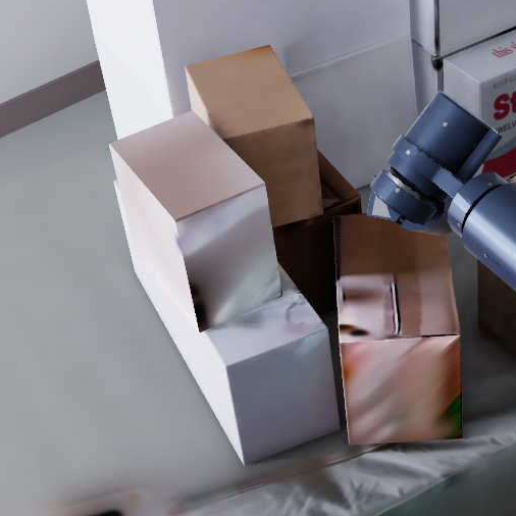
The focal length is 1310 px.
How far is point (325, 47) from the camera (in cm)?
179.5
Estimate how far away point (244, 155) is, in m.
1.539
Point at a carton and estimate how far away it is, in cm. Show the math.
Position in the image: (398, 318)
Endpoints: (338, 330), (459, 323)
Apparent size = sqrt((459 - 338)**2 + (330 - 323)**2) = 121 px
Actual size ~ 13.3 cm
Distance from the camera = focal length * actual size / apparent size = 1310 * 13.3 / 121 = 144.0 cm
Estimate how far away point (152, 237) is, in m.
1.521
